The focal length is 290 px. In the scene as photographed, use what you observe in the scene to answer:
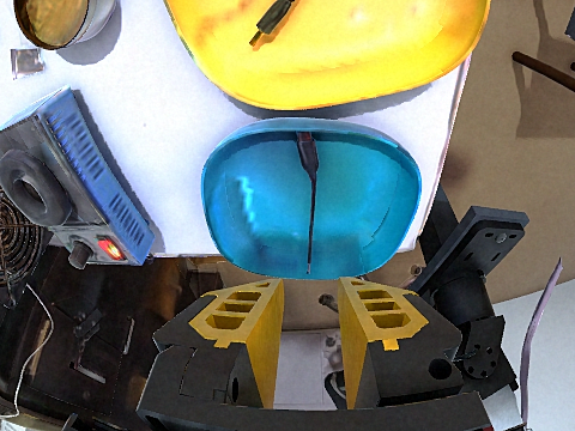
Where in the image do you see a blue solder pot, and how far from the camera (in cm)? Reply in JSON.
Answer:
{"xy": [47, 188], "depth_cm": 14.8}

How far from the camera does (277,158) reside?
19.0 centimetres

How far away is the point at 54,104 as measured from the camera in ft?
0.449

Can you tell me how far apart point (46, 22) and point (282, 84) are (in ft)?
0.507

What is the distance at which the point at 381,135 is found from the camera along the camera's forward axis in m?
0.143

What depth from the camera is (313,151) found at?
174 mm

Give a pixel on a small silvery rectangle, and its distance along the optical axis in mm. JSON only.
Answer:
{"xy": [23, 59], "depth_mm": 131}

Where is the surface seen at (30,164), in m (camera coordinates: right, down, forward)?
(-0.169, -0.027, 0.138)

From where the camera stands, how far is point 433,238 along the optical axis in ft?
1.075

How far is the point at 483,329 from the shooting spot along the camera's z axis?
215 mm

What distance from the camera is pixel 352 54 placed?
0.133 m

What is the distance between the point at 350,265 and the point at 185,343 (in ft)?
0.642

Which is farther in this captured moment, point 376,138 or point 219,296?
point 376,138

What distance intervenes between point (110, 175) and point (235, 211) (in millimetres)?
102

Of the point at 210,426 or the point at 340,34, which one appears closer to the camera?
the point at 210,426

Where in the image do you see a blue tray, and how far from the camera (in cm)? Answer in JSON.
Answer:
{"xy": [362, 195], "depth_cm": 20.9}

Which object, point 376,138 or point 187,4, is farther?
point 376,138

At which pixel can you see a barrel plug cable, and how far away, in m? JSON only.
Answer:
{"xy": [284, 5], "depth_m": 0.112}

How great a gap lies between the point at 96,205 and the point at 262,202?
127 millimetres

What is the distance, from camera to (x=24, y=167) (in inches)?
5.37

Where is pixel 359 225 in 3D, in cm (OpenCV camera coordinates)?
(5.9, 0.9, 23.5)
